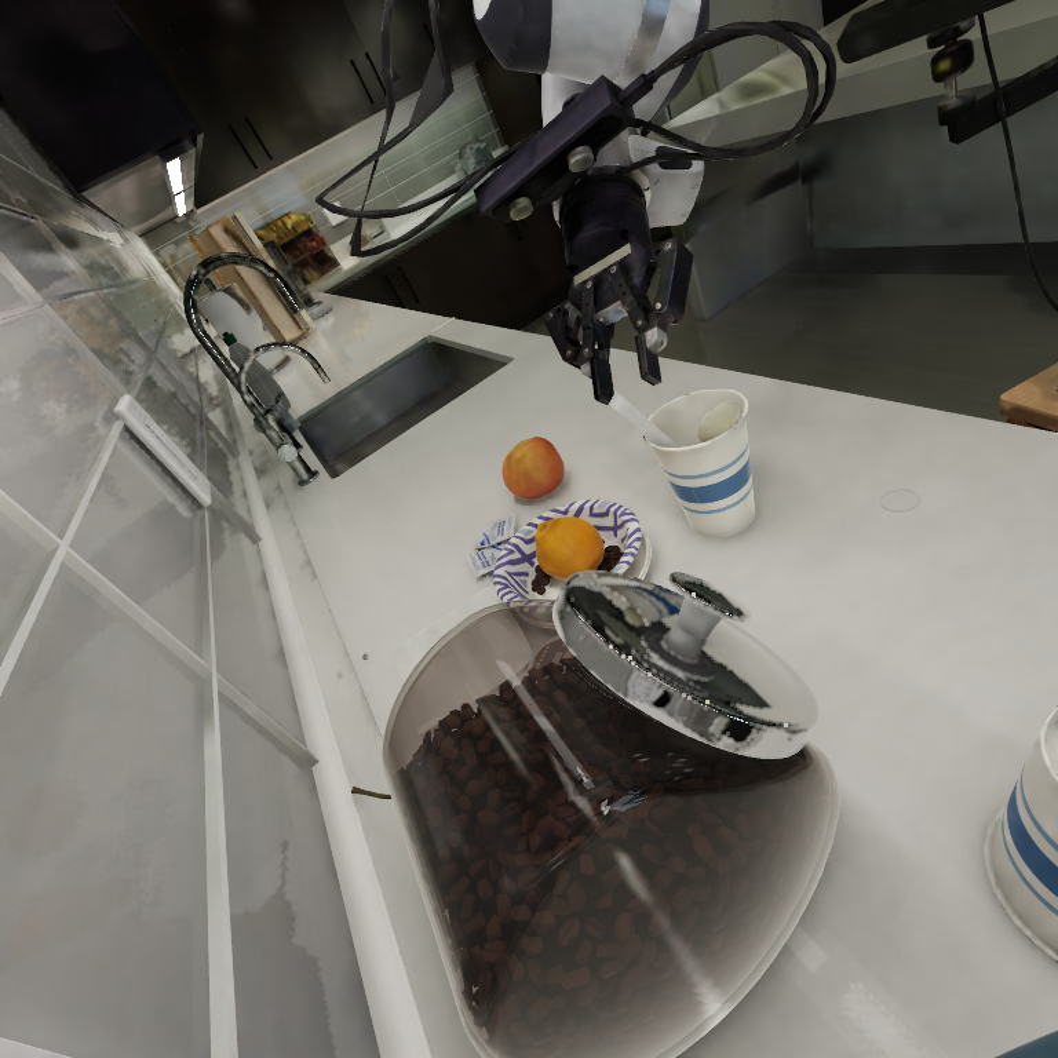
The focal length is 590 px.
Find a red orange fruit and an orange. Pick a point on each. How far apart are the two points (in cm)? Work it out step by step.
Red orange fruit: at (535, 478), depth ~ 69.1 cm
Orange: at (566, 536), depth ~ 54.1 cm
Gap in the image plane ~ 7.2 cm
Depth gap = 69.1 - 54.1 = 15.0 cm
Distance = sqrt(gap in the image plane**2 + depth gap**2) = sqrt(7.2**2 + 15.0**2) = 16.6 cm
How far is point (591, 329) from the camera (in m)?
0.498
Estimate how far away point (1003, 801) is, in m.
0.312
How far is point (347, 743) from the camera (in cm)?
42.9
